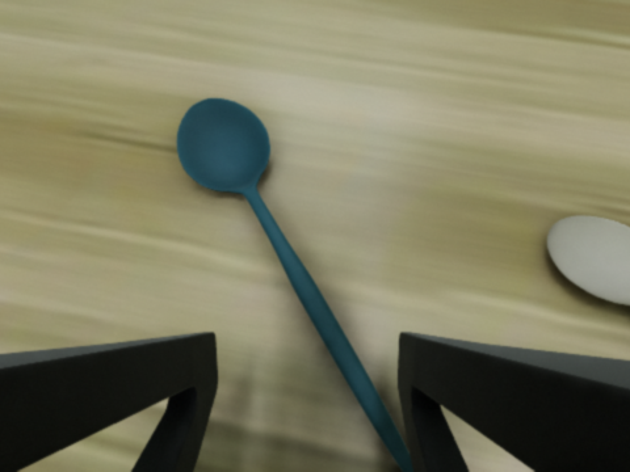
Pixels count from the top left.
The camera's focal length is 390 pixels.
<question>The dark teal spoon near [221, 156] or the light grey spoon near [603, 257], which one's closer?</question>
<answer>In the depth comparison of the light grey spoon near [603, 257] and the dark teal spoon near [221, 156], the closer one is the light grey spoon.</answer>
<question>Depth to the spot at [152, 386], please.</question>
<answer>The range from the camera to the spot at [152, 386] is 6.2 centimetres.</answer>
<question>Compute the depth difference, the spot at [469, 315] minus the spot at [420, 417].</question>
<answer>The depth gap between the spot at [420, 417] and the farther spot at [469, 315] is 7.3 centimetres.</answer>
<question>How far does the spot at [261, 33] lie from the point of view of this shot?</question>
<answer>The spot at [261, 33] lies at roughly 22.6 centimetres from the camera.</answer>
